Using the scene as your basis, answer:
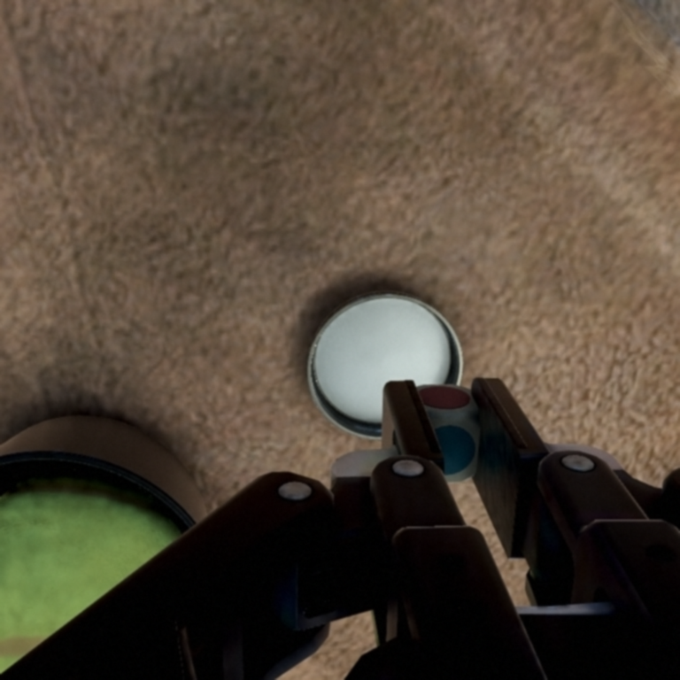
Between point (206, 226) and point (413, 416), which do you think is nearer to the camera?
point (413, 416)

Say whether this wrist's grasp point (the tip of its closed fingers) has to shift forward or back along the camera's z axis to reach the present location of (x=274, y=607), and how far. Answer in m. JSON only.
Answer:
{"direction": "back", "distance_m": 0.052}

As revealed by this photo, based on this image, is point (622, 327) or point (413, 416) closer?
point (413, 416)

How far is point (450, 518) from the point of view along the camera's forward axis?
11.3 cm

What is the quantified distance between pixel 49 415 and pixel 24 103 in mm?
88

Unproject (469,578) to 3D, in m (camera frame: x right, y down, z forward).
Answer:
(0.015, 0.028, 0.094)

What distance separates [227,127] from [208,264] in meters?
0.038

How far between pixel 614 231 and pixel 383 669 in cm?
16.8

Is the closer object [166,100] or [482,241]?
[166,100]

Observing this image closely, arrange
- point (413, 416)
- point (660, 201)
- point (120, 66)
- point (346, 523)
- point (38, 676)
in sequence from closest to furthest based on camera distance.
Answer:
point (38, 676) < point (346, 523) < point (413, 416) < point (120, 66) < point (660, 201)

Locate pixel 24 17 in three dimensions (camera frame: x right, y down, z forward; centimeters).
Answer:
(-7.8, -8.0, 19.5)

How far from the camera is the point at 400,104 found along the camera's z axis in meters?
0.208

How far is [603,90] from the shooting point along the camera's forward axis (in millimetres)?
201

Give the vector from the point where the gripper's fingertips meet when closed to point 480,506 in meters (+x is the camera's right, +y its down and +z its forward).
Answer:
(0.023, 0.036, 0.080)

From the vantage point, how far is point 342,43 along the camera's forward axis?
202 mm

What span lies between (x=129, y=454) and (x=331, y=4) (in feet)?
0.414

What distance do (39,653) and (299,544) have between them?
3.8cm

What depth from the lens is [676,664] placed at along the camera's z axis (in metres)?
0.082

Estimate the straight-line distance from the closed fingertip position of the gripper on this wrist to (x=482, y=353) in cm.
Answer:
6.7

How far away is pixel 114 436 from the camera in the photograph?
215 mm

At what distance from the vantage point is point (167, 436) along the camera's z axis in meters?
0.236

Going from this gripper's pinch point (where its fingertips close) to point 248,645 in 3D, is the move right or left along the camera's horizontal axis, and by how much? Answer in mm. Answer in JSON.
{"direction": "left", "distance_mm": 36}

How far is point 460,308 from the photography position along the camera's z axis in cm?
22.9

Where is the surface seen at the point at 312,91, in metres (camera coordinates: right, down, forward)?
(-0.007, -0.064, 0.205)

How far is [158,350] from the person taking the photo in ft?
0.741

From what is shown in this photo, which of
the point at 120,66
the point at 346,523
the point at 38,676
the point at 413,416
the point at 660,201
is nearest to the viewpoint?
the point at 38,676

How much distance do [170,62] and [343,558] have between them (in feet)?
0.450
